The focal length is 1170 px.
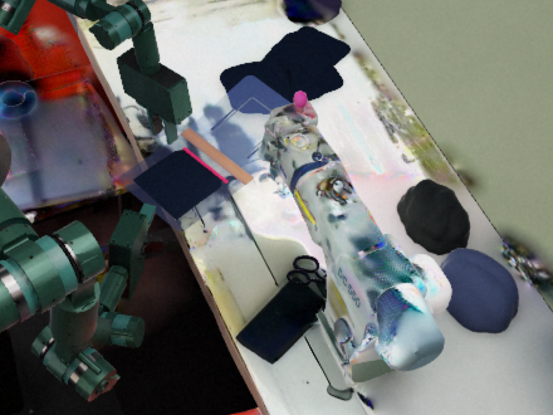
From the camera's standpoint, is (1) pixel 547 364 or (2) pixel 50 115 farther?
(2) pixel 50 115

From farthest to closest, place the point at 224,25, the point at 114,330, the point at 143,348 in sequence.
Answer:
1. the point at 143,348
2. the point at 224,25
3. the point at 114,330

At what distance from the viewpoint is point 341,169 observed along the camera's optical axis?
2052 mm

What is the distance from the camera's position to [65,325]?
1585 mm

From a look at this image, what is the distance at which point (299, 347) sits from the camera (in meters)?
2.099

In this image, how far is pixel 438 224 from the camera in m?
2.229

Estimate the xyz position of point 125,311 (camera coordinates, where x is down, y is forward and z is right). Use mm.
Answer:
(270, 3025, -394)

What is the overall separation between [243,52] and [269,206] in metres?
0.431

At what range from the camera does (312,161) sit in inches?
81.23

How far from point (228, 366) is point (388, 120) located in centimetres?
84.2

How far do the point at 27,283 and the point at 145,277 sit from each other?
1.699 m

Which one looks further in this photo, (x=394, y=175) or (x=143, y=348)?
(x=143, y=348)

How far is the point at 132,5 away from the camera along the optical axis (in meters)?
2.039

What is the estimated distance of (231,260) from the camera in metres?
2.205

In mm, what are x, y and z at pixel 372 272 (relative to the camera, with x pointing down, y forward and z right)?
(106, 1929, 158)

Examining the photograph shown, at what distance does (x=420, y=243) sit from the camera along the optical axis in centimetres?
225.5

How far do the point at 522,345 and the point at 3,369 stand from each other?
3.219 ft
